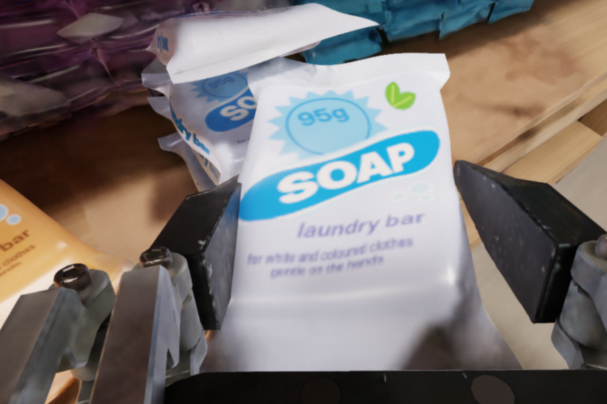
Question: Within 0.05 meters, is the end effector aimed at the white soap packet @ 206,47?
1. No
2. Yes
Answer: 1

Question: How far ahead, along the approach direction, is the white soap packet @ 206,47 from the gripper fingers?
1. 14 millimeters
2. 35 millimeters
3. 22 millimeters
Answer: 2

